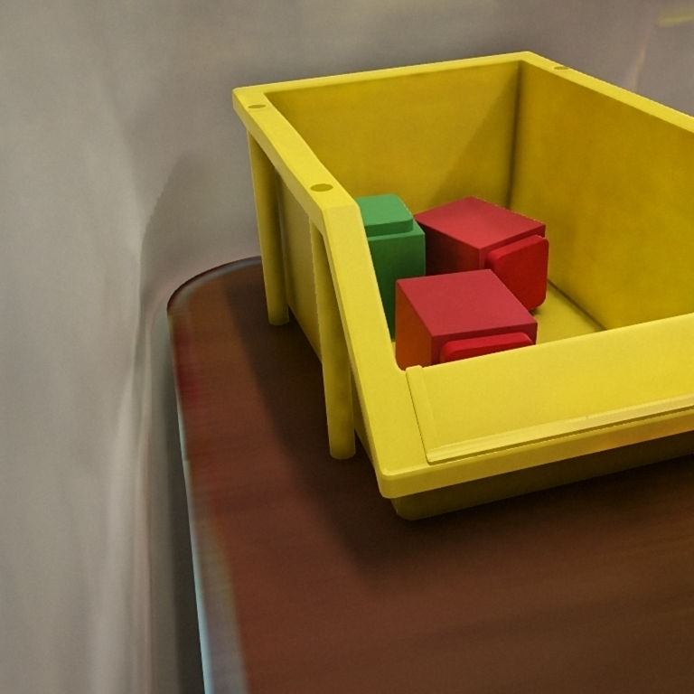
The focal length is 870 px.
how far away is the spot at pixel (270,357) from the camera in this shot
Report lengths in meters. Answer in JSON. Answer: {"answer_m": 0.30}
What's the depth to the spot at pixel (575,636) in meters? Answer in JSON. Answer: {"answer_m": 0.19}
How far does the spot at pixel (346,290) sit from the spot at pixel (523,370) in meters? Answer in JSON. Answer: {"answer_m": 0.05}
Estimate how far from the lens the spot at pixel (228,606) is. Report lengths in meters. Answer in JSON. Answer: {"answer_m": 0.20}
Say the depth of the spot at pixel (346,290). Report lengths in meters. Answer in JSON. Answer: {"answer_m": 0.20}
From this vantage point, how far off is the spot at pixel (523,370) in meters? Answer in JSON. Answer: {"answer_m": 0.20}
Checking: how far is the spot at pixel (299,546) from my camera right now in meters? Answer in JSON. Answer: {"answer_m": 0.22}
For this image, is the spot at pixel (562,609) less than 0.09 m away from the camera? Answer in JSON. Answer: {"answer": false}
